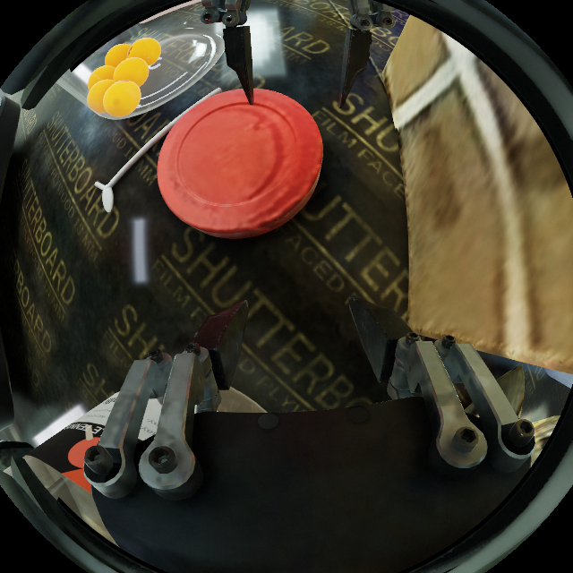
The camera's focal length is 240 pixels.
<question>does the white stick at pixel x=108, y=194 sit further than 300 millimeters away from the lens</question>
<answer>No.</answer>
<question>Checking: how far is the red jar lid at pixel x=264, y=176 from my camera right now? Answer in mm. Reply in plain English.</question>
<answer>Roughly 151 millimeters from the viewpoint.</answer>
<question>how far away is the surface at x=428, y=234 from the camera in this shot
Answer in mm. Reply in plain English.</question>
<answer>It's about 142 millimeters away.</answer>
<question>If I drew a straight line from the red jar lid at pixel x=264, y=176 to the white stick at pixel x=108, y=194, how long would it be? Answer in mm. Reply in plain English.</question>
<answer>I'd say 152 millimeters.</answer>
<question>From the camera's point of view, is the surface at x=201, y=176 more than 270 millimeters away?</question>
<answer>No.</answer>
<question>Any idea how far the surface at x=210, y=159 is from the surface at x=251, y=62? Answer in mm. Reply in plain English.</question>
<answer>About 77 millimeters apart.</answer>
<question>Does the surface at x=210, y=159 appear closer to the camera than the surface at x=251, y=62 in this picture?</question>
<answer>No.</answer>
